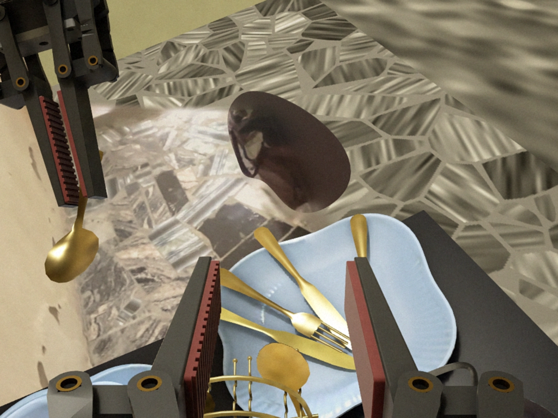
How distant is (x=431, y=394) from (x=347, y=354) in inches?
20.23

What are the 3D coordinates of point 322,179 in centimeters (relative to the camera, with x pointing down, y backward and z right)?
(-9.2, -186.3, 13.6)

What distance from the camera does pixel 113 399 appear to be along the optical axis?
147mm

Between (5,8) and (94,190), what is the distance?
0.419 feet

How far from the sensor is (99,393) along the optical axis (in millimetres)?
149

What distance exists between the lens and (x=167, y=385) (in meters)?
0.14

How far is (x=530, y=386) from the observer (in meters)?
0.57

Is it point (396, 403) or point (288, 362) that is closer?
point (396, 403)

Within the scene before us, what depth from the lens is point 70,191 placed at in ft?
1.24

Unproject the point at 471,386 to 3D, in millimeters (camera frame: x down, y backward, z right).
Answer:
(45, -152, 49)

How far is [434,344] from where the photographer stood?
0.61 metres

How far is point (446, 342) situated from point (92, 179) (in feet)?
1.31

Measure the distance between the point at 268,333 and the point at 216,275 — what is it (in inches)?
18.41

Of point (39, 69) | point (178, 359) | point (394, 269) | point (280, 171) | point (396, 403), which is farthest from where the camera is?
point (280, 171)

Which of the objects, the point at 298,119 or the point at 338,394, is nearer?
the point at 338,394

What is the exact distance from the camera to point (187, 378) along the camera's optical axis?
0.16 metres

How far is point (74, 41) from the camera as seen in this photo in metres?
0.40
